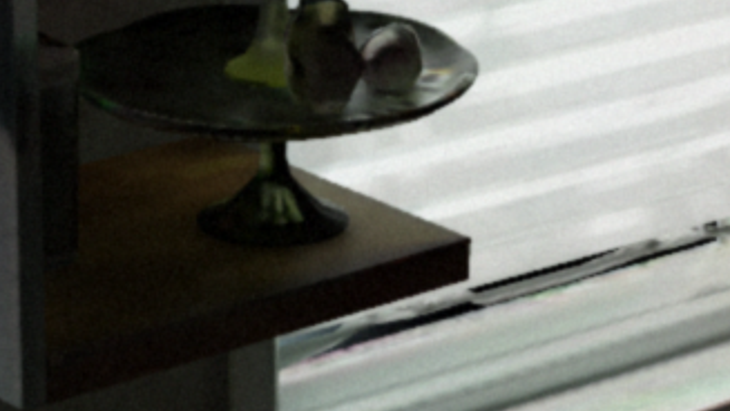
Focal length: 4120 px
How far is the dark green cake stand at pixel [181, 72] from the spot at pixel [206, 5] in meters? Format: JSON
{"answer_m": 0.15}
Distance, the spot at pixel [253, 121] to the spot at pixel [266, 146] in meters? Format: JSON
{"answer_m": 0.12}
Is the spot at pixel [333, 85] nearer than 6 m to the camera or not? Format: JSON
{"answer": true}
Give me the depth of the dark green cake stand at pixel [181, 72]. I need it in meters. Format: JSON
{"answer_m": 3.05}
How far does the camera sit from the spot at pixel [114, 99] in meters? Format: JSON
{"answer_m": 2.99}
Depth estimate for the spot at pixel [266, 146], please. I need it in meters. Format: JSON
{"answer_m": 3.07}
